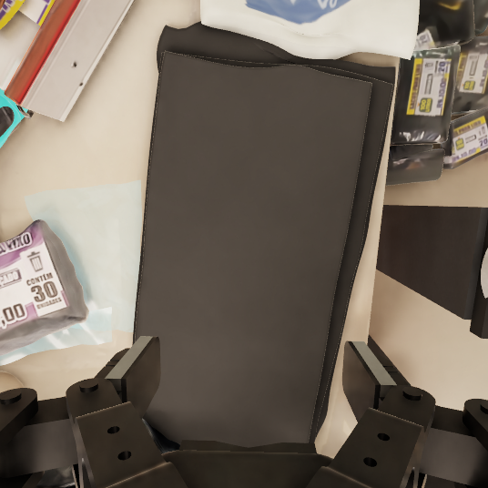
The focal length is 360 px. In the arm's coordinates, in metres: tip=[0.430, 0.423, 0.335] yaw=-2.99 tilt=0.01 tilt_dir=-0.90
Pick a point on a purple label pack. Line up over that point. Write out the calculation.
Purple label pack: pixel (58, 285)
Spot straight below the gripper: (256, 258)
Gap right in the image ≈ -0.229 m
Gap up in the image ≈ -0.034 m
Image right, in the arm's axes = (cos(yaw), sin(yaw)) = (cos(-2.99), sin(-2.99)) = (-0.989, -0.151)
Image up, in the arm's axes = (-sin(yaw), cos(yaw)) = (0.151, -0.989)
Move = gap right × image right + gap up × image up = -0.229 × (-0.989, -0.151) + (-0.034) × (0.151, -0.989) = (0.221, 0.068) m
Goal = tip + move = (0.430, 0.423) + (0.221, 0.068) = (0.651, 0.491) m
Length of the move = √(0.221² + 0.068²) = 0.231 m
Lined up before moving (within 0.02 m)? 0.231 ≥ 0.02, so no
